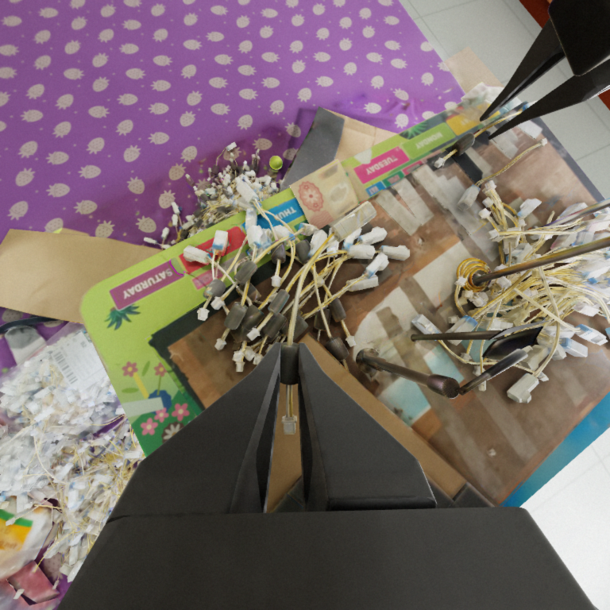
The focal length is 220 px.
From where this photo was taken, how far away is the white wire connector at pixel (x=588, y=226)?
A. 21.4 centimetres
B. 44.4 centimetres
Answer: A
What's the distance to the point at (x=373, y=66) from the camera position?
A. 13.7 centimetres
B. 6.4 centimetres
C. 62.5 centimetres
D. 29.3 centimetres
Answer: C
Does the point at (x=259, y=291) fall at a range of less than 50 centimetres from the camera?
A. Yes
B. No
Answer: A
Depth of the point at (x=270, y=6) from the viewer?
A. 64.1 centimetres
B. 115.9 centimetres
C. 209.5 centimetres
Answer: A
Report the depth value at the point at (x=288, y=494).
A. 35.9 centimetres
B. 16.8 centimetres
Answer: B
